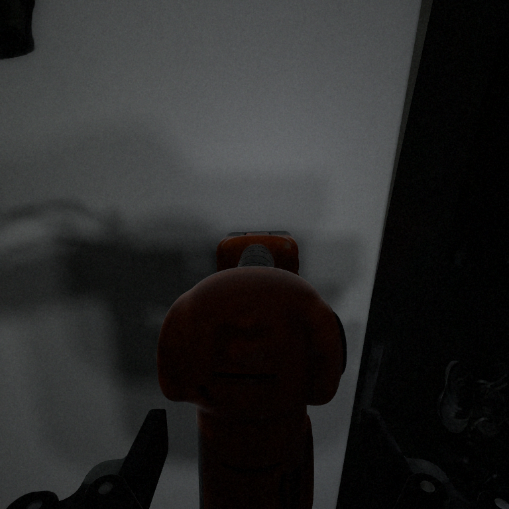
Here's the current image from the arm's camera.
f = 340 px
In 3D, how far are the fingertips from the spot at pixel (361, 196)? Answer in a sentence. I estimate 25.7 cm.
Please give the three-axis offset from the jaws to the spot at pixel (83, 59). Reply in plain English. Approximately 17.6 cm to the left, 23.6 cm up and 22.0 cm forward.
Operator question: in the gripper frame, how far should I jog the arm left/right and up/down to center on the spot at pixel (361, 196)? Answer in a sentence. The sideways and vertical offset from the gripper's axis to the spot at pixel (361, 196) is 10.8 cm to the right and 10.0 cm up.
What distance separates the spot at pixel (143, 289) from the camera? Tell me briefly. 38.0 cm.
